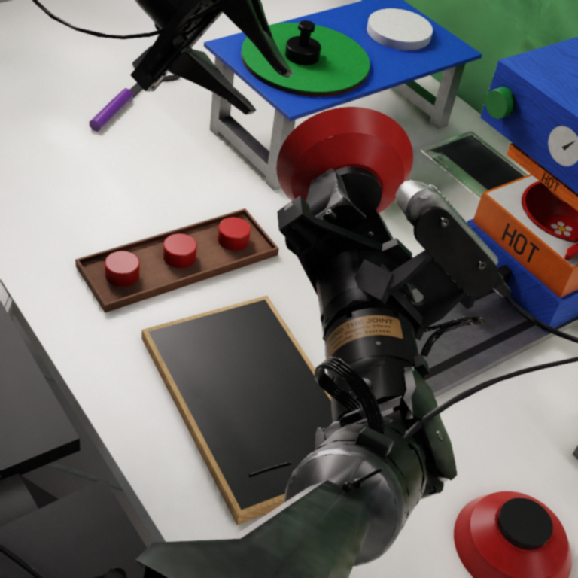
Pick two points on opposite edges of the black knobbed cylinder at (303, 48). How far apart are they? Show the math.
Actual size ≈ 5.1 cm
Edges: (303, 20), (303, 65)
Apparent size = 65 - 20 = 45 px
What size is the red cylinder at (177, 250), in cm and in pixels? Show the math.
Actual size ≈ 3.5 cm
Edges: (163, 250), (196, 250)
Apparent size = 196 - 163 = 33 px
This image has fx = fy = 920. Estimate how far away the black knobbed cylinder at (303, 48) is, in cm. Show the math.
Distance = focal length × actual size / apparent size = 920 × 5.1 / 45 = 104.3 cm
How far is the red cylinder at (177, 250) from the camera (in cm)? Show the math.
Distance = focal length × actual size / apparent size = 920 × 3.5 / 33 = 97.6 cm
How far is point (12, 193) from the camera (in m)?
1.065
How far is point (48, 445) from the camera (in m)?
0.813
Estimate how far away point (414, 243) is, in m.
1.089
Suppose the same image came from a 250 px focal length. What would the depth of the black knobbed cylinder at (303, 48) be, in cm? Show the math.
Distance = focal length × actual size / apparent size = 250 × 5.1 / 45 = 28.3 cm
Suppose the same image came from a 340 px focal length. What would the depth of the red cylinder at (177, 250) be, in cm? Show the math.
Distance = focal length × actual size / apparent size = 340 × 3.5 / 33 = 36.1 cm
